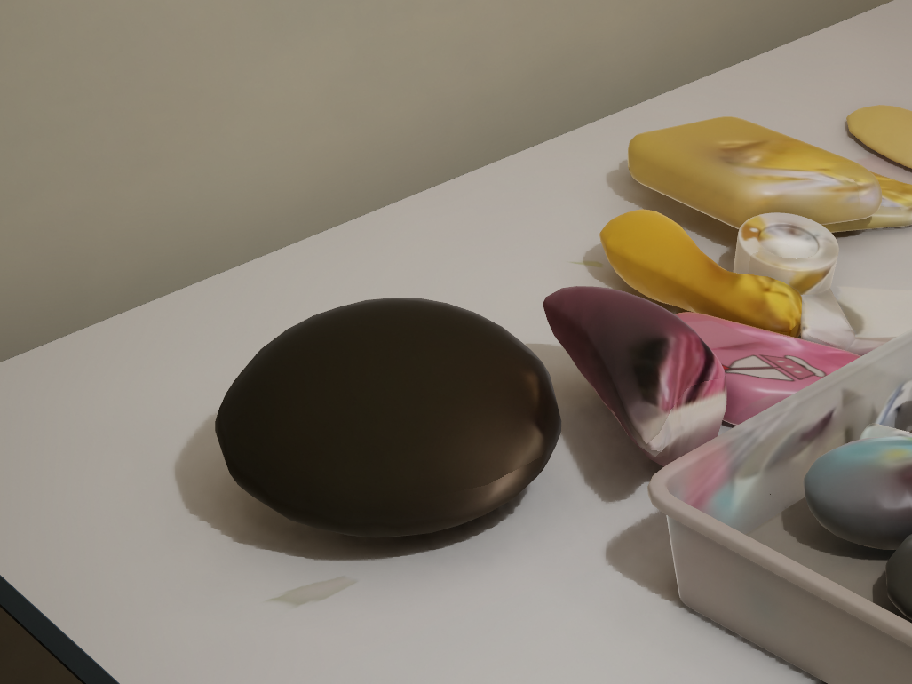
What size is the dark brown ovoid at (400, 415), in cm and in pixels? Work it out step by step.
Actual size ≈ 23.1 cm
Opposite edges: (224, 459), (550, 378)
Size in pixels = √((550 − 224)² + (459 − 378)²) = 336 px
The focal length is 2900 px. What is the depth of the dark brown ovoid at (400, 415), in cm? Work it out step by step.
Distance from the camera = focal length × actual size / size in pixels = 2900 × 23.1 / 336 = 199.4 cm
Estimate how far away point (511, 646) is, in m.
1.91
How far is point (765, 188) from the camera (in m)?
2.30
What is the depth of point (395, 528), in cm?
196.5
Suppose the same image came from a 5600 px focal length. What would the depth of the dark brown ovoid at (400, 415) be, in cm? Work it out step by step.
Distance from the camera = focal length × actual size / size in pixels = 5600 × 23.1 / 336 = 385.0 cm
